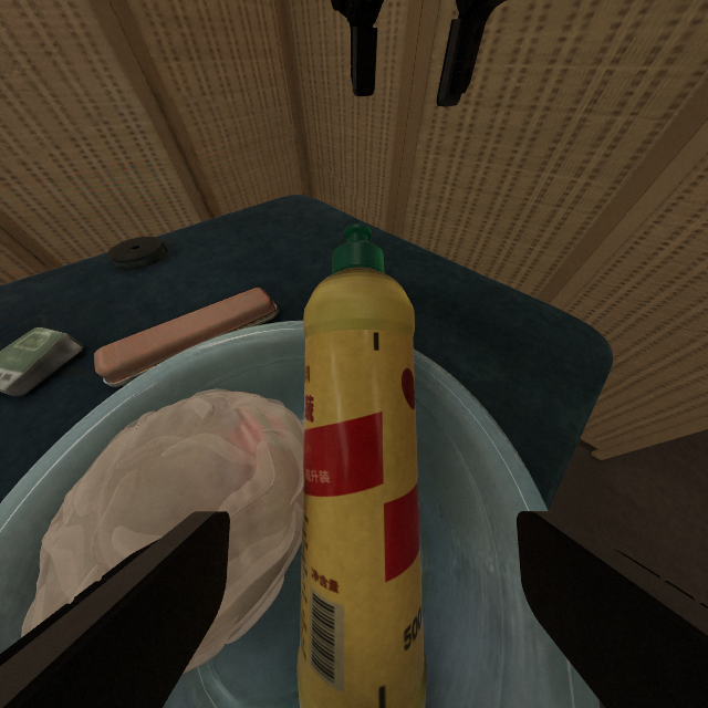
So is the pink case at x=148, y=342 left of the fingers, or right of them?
In the photo, the pink case at x=148, y=342 is found to the left of the gripper.
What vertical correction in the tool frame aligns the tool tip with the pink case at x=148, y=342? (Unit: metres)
The gripper's vertical error to the pink case at x=148, y=342, expressed in its own frame, is 0.085 metres up.
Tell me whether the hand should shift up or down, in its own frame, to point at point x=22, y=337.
In the gripper's frame, the vertical direction toward point x=22, y=337 is up.
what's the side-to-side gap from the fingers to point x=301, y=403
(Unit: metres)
The TCP must translate sideways to align with point x=301, y=403, by 0.055 metres to the left.
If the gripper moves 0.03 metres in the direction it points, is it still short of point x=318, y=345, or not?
Yes.
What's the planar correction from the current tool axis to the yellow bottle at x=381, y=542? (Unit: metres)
To center the yellow bottle at x=381, y=542 on the tool axis, the gripper moves 0.006 metres to the right and 0.025 metres down.
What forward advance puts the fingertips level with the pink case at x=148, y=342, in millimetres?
The fingertips would come level with the pink case at x=148, y=342 after a forward move of 192 millimetres.
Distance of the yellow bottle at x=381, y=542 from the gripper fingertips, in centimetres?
The gap between the jaw tips and the yellow bottle at x=381, y=542 is about 4.9 centimetres.
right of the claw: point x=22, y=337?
No.
